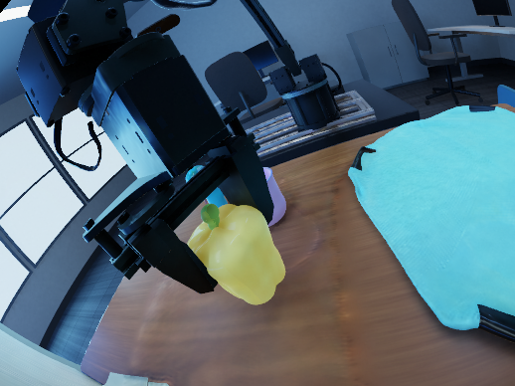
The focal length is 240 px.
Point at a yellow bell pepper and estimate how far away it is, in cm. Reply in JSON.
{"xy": [239, 252], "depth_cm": 10.9}
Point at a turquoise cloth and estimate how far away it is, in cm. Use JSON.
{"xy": [469, 202], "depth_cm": 14.2}
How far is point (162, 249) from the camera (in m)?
0.090
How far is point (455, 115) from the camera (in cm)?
23.5
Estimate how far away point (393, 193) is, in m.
0.193
